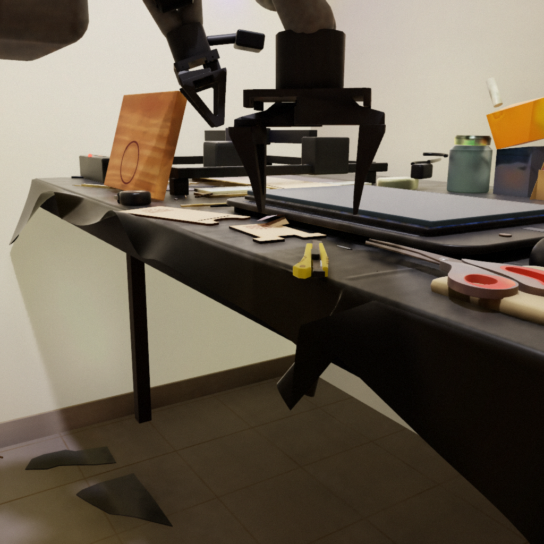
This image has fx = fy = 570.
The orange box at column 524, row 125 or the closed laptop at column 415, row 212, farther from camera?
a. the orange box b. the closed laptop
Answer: a. the orange box
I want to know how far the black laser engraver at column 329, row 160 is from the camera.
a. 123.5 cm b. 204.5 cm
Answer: a. 123.5 cm
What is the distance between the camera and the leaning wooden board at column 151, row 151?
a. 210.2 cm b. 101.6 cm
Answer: b. 101.6 cm
